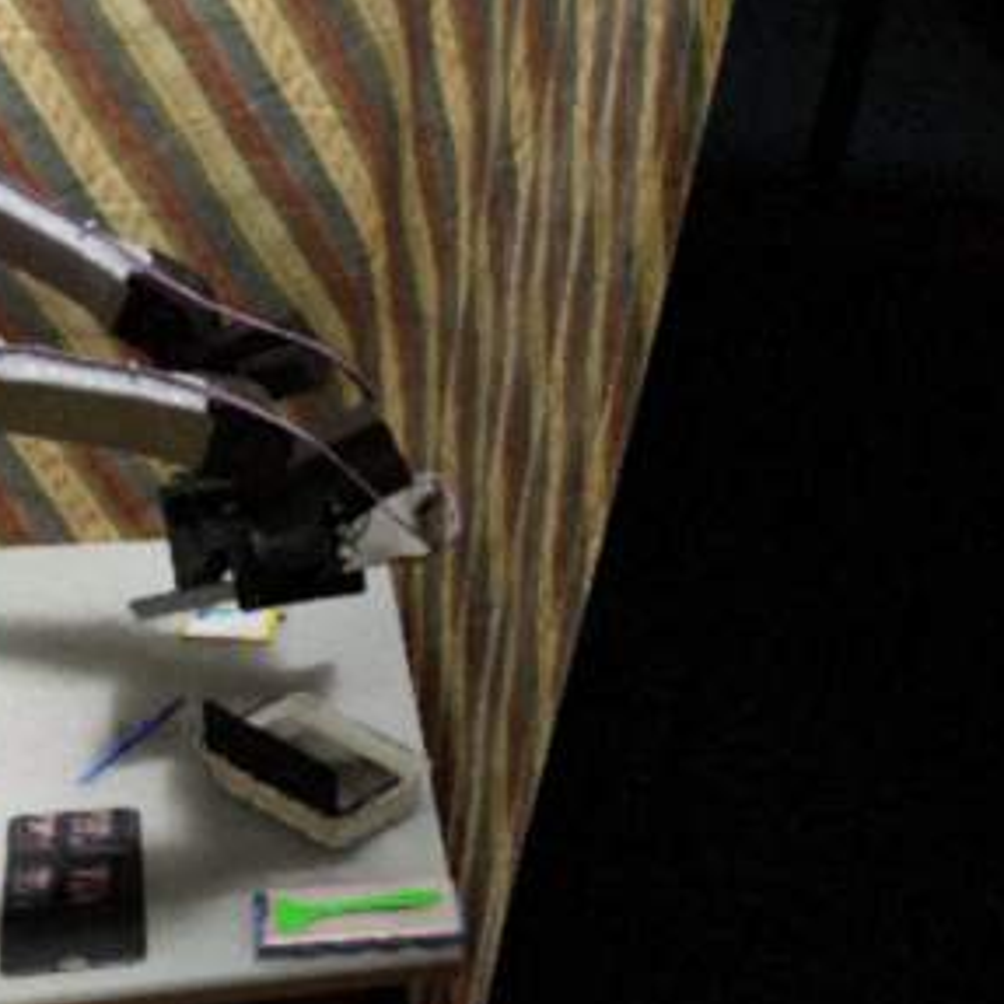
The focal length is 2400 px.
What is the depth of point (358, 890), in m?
1.87
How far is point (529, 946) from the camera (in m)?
2.26
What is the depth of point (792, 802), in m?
2.59
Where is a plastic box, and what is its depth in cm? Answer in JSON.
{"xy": [344, 725], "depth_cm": 204.3}
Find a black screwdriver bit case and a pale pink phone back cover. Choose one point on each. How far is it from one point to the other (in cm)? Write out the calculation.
Black screwdriver bit case: pixel (106, 928), depth ≈ 181.4 cm
Pale pink phone back cover: pixel (362, 932), depth ≈ 182.0 cm
Gap across the image ≈ 19.2 cm
Depth gap = 182.0 - 181.4 = 0.6 cm
Total distance = √(gap across the image² + depth gap²) = √(19.2² + 0.6²) = 19.2 cm
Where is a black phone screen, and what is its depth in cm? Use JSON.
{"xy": [267, 750], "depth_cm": 194.2}
